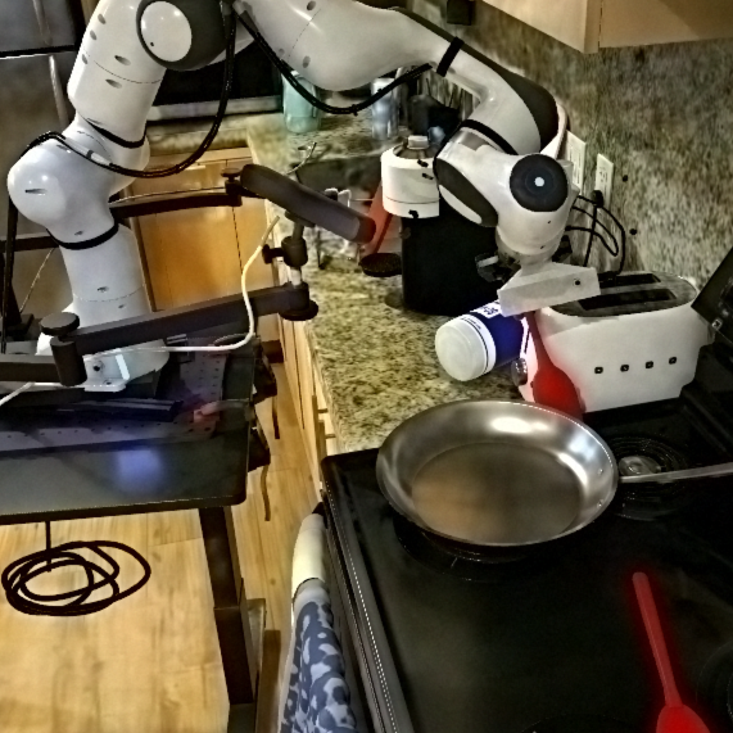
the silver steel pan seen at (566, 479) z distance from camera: 1.21 m
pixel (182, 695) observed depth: 2.08 m
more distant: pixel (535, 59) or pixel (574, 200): Pixel (535, 59)
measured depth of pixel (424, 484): 1.22 m
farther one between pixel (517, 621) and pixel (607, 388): Pixel (607, 388)
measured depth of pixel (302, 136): 2.83 m
